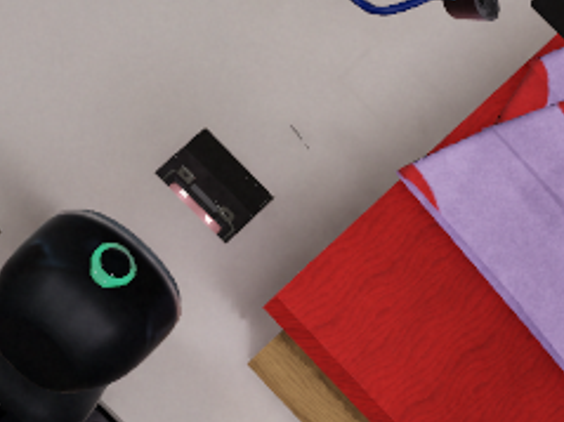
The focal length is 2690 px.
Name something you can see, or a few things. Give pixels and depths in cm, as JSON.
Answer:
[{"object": "red board", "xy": [392, 281], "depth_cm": 179.2}]

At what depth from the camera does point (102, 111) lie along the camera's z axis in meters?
1.88

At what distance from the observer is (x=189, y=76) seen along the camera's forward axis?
6.325 ft

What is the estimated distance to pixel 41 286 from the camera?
5.396ft

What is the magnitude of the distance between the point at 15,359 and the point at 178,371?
167mm

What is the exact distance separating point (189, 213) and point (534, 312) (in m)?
0.25

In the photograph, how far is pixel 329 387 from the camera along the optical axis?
1.80 meters

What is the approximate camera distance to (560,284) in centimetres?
184.3

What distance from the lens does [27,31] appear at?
188.2cm

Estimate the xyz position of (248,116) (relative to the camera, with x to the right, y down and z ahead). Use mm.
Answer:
(-24, -68, 1935)

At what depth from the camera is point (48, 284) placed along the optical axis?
1.64 meters

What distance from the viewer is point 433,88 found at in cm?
202.5

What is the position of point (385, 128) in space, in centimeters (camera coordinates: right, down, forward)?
(7.7, -6.1, 198.7)
